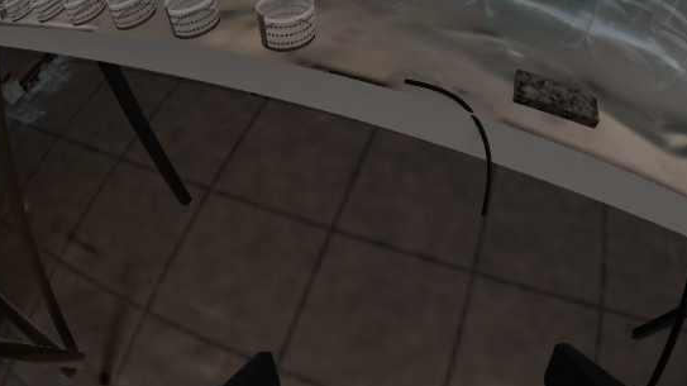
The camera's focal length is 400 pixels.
Q: Please report the up or down distance, in the wrist camera image, between the gripper's pointing line and the white ring at (82,0). No need to be exact.
A: Looks like 12 cm up.
Q: What's the lateral misalignment of the white ring at (82,0) relative to the jaws? No need to be exact.
A: 23 cm left or so.
Q: In image space from the wrist cam, does the gripper go up or down toward pixel (488,155)?
A: Should be up.
Q: Right or left: which way to slide the gripper toward pixel (172,17)?
A: Going by the photo, left.
Q: how far do I still have to push forward to be even with the white ring at (82,0)
No need to be exact.
A: It's 19 cm.
